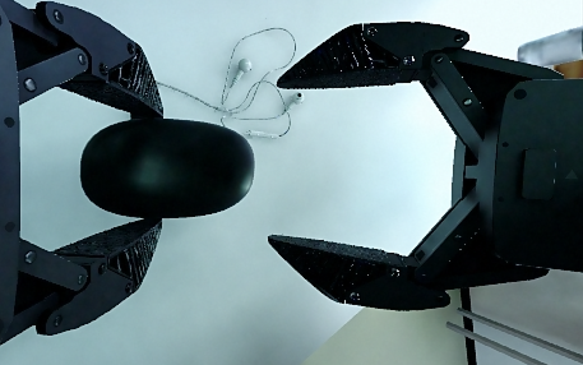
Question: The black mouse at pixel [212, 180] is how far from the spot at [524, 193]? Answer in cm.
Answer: 15.0 centimetres

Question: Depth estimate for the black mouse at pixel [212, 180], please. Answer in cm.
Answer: 16.7 centimetres

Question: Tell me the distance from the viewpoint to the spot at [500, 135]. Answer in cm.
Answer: 13.2 centimetres

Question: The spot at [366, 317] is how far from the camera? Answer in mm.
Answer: 1728 millimetres

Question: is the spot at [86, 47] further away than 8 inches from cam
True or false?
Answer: false

